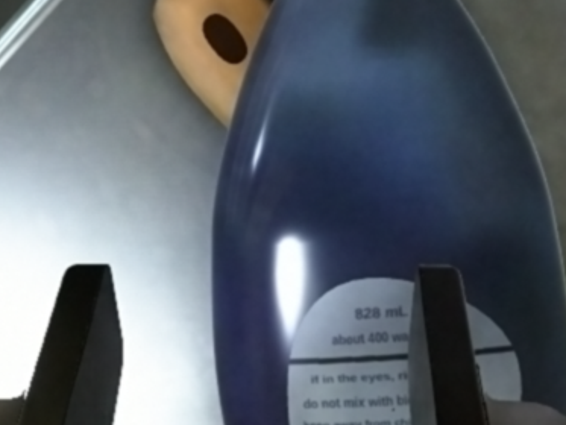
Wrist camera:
How far into the scene is the spot at pixel (509, 40), counting from the camera? -> 308 millimetres
How far into the scene is the spot at pixel (246, 20), counting from the camera? -> 299 millimetres
How far into the scene is the spot at pixel (255, 56), counting from the camera? -> 261 millimetres
How far into the scene is the spot at pixel (319, 396), counting from the camera? -> 266 millimetres
